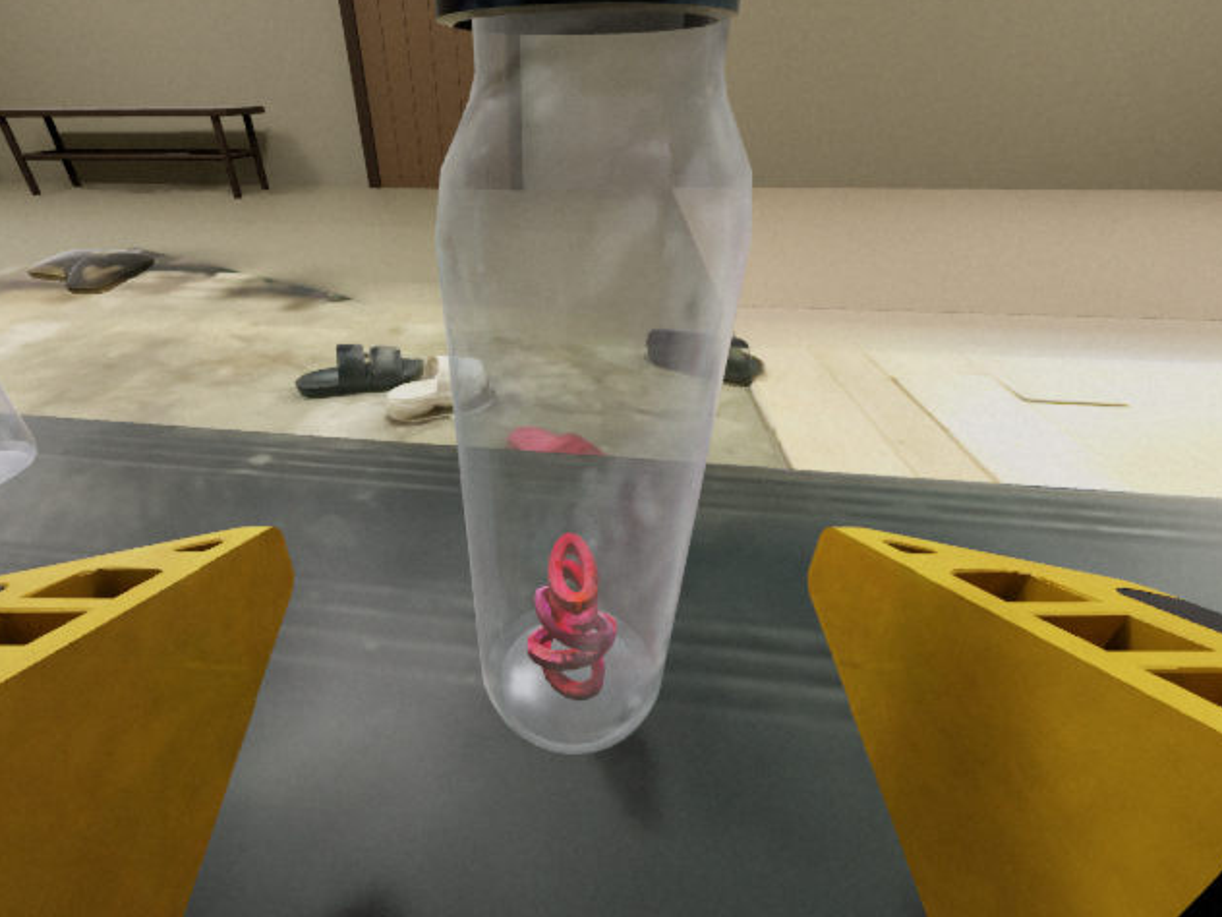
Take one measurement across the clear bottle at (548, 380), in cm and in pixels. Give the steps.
Physical size ≈ 4.0 cm
Endpoints: (450, 380), (723, 380)
Apparent size = 723 − 450 = 273 px
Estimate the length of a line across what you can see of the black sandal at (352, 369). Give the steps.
Physical size ≈ 24.9 cm
Endpoints: (305, 374), (421, 362)
Apparent size = √((421 − 305)² + (374 − 362)²) = 117 px
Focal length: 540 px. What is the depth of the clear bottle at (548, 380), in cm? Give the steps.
Depth = focal length × physical size ÷ apparent size = 540 × 4.0 ÷ 273 = 7.9 cm
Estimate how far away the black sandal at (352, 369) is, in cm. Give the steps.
Depth = focal length × physical size ÷ apparent size = 540 × 24.9 ÷ 117 = 114.9 cm
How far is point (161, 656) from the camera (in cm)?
6.7
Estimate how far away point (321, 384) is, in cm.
114.5
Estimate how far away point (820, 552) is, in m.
0.096
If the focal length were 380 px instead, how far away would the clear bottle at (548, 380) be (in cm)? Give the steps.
Depth = focal length × physical size ÷ apparent size = 380 × 4.0 ÷ 273 = 5.6 cm
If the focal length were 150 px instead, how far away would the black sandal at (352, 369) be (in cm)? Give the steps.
Depth = focal length × physical size ÷ apparent size = 150 × 24.9 ÷ 117 = 31.9 cm
